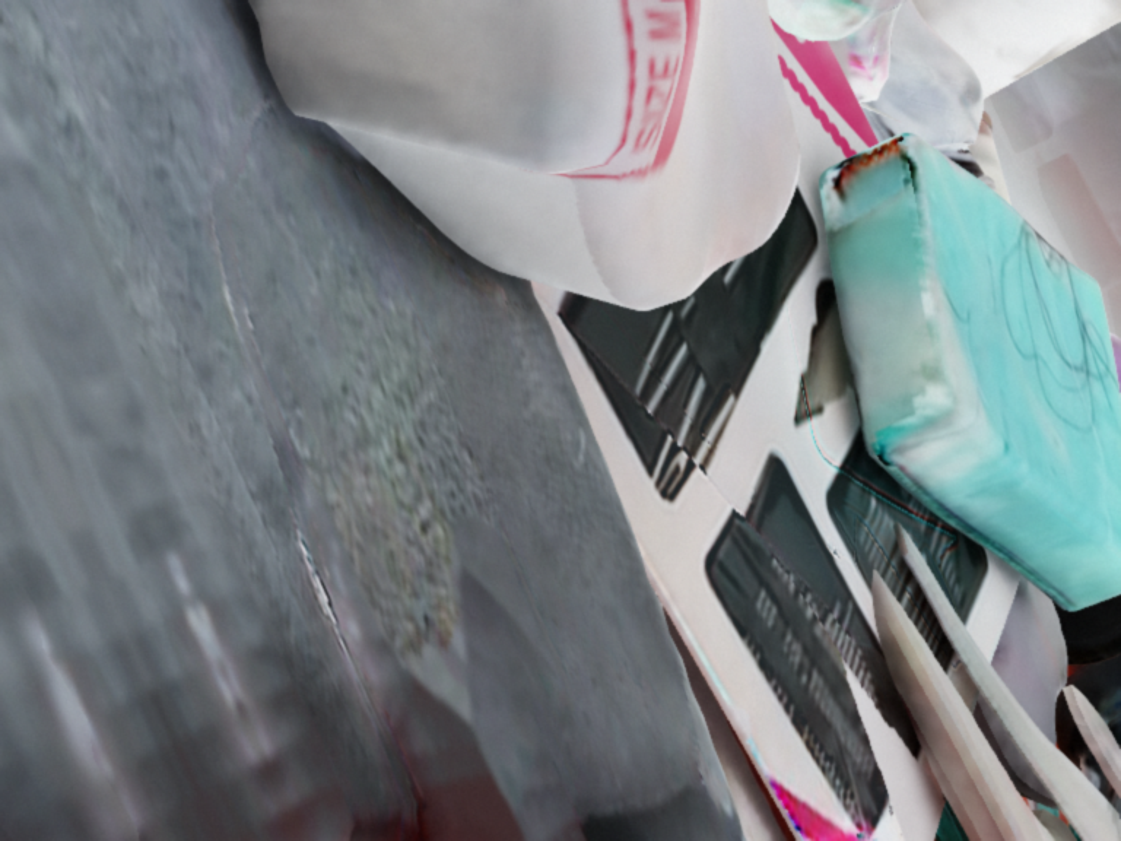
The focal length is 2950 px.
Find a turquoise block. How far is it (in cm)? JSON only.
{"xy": [907, 225], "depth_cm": 52.8}
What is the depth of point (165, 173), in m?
0.30
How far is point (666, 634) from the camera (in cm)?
38.0
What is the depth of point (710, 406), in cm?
48.3
